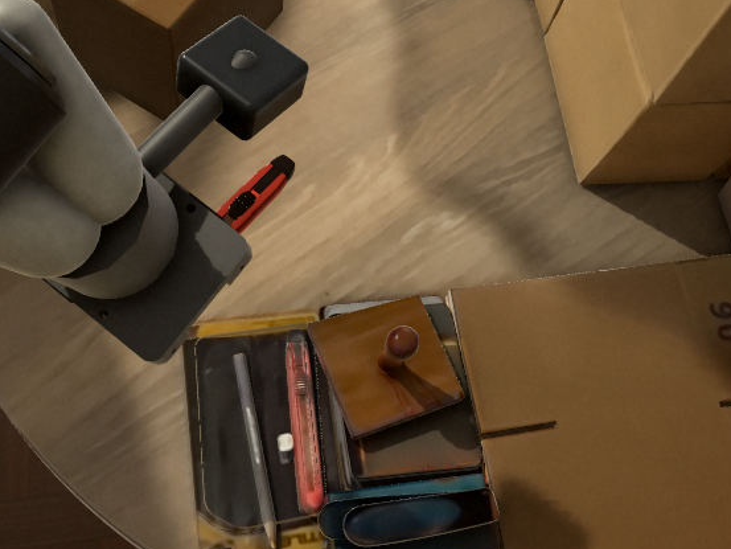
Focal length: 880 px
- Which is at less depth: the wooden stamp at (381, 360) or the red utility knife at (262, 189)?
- The red utility knife.
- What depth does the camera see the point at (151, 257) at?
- 346 mm.
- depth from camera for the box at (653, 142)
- 660 mm.
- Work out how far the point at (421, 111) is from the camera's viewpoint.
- 730 mm.
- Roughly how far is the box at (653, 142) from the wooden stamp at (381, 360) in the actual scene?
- 265 mm.
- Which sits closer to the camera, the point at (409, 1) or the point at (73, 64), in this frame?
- The point at (73, 64).
